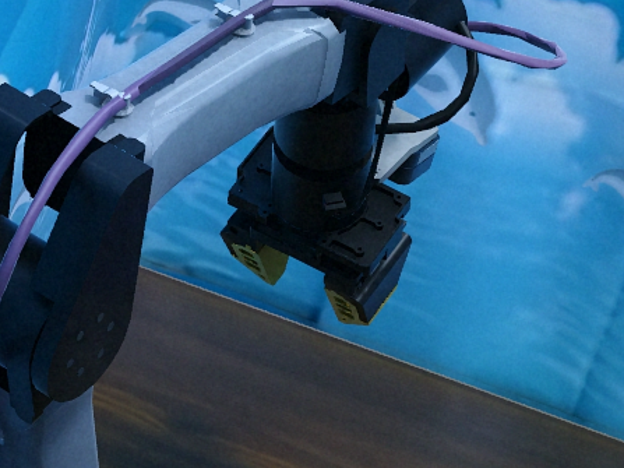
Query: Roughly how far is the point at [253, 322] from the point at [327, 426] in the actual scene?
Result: 0.12 m.
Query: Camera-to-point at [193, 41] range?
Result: 1.28 m.
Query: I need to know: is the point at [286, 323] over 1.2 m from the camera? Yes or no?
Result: Yes.
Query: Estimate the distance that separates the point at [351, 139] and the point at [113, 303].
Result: 0.24 m.
